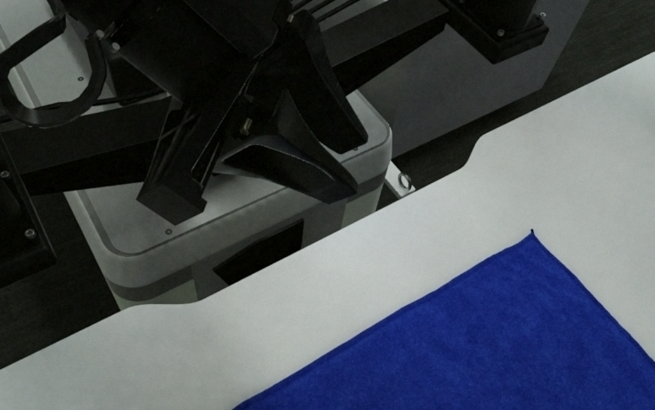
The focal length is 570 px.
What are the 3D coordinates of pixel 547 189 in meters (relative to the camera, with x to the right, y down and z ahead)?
(0.235, -0.017, 0.605)

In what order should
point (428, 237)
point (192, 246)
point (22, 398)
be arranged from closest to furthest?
point (22, 398) → point (428, 237) → point (192, 246)

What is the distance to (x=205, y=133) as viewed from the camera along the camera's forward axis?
0.218 meters

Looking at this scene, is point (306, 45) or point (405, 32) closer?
point (306, 45)

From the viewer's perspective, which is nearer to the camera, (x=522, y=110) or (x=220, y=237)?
(x=220, y=237)

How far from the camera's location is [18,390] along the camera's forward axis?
0.436m

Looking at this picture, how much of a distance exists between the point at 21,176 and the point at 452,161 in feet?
4.155

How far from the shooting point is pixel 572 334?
1.660ft

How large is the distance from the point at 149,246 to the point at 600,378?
20.64 inches

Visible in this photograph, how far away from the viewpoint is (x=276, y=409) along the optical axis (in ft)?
1.456

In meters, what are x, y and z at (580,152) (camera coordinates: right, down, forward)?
(0.286, -0.059, 0.641)

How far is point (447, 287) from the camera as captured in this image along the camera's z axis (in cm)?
52.1

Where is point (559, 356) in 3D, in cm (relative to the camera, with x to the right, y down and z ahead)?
(20.2, 13.1, 49.3)

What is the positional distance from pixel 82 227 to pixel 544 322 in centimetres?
60.5

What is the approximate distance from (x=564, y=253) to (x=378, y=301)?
0.651 ft

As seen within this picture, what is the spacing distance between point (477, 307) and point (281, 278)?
0.179 meters

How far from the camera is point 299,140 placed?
24.9cm

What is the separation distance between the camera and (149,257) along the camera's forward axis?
0.724m

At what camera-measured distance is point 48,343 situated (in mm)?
1203

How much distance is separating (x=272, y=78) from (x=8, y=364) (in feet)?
3.785

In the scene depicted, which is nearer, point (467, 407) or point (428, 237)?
point (467, 407)

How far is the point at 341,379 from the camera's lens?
1.517ft

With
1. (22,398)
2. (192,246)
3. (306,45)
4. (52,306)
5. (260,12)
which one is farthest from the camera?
(52,306)
